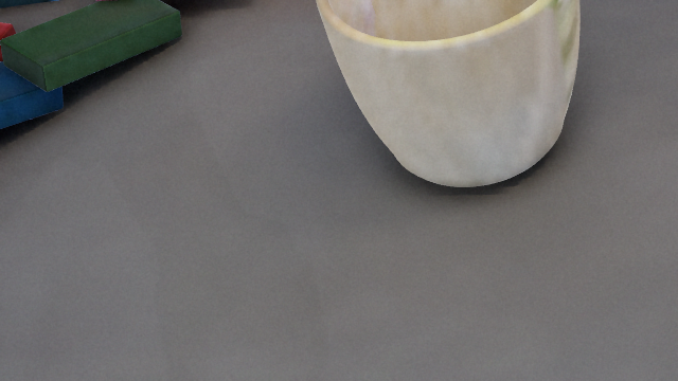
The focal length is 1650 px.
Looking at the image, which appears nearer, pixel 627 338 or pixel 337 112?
pixel 627 338

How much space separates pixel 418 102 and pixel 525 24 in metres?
0.028

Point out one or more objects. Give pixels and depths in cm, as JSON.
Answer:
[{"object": "green block", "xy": [53, 43], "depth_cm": 42.8}]

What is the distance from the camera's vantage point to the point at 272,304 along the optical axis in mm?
364

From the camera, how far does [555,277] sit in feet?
1.155

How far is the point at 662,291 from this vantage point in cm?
34.3

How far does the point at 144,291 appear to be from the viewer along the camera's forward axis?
0.376m

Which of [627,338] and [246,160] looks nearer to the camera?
[627,338]

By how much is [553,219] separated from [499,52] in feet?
0.150

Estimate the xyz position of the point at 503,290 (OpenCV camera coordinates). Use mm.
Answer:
(35, 21, 352)

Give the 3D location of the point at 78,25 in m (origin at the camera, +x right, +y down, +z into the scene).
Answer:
(-0.069, -0.044, 0.436)

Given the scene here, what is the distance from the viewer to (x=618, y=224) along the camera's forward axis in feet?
1.180

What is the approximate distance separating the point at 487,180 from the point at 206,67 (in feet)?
0.323

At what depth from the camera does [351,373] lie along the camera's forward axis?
13.55 inches

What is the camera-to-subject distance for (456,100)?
347 mm

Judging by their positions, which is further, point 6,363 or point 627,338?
point 6,363

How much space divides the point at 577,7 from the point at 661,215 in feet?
0.160

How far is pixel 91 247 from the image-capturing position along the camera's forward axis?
0.391 m
